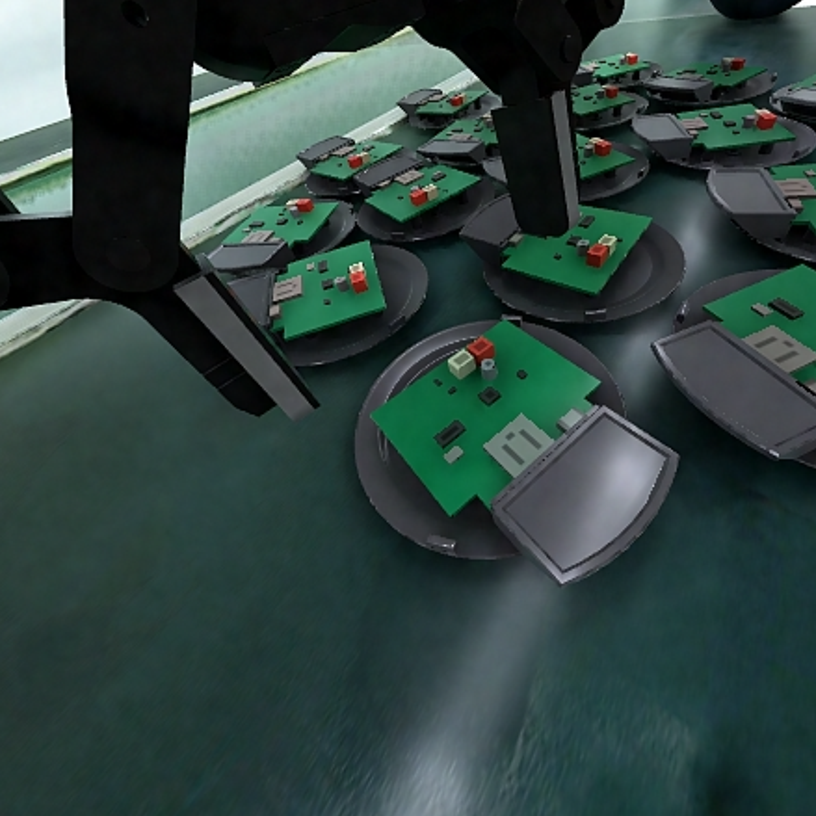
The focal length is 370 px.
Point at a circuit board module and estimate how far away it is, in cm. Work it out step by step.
Location: (508, 409)
Endpoints: (420, 544), (602, 362)
Span in the image = √((602 - 420)² + (544 - 362)²) = 257 px
True span ≈ 8.2 cm
Depth = focal length · true span / span in the image = 370 · 8.2 / 257 = 11.8 cm
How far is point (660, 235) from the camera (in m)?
0.176
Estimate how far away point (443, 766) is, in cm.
7.7
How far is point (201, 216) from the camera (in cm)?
28.3
